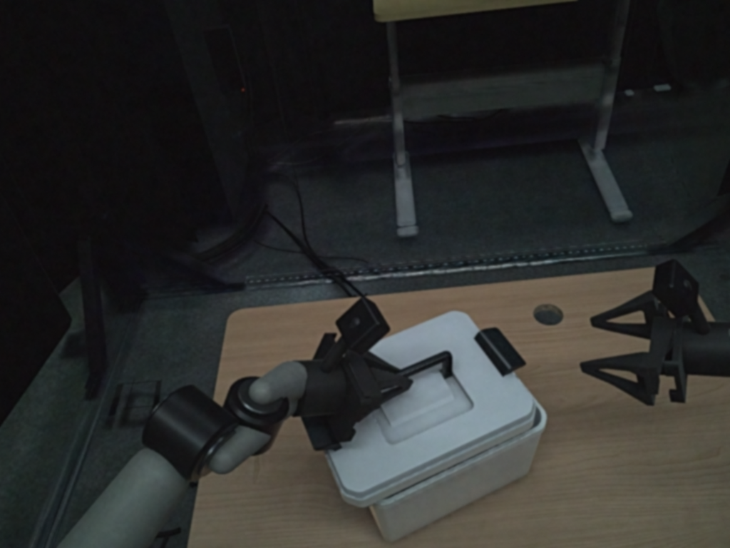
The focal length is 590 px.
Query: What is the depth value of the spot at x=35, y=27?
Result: 1.46 metres
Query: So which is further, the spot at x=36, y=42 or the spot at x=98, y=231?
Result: the spot at x=98, y=231
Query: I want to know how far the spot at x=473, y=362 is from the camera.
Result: 0.71 metres
